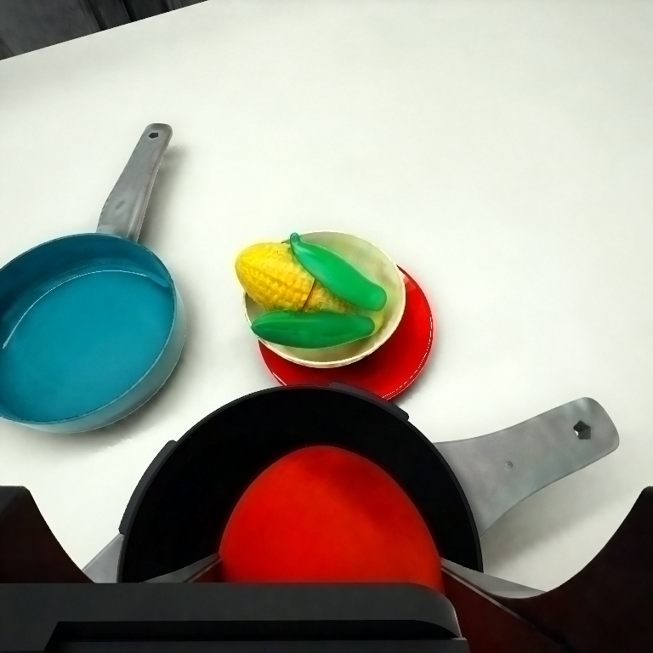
Input: What is the remaining forward travel for the fingers to reach the small blue frying pan at (99,331)? No need to be exact.
Output: About 0.15 m.
Input: Looking at the gripper, is the small blue frying pan at (99,331) off to its left or its right?
Output: Left.
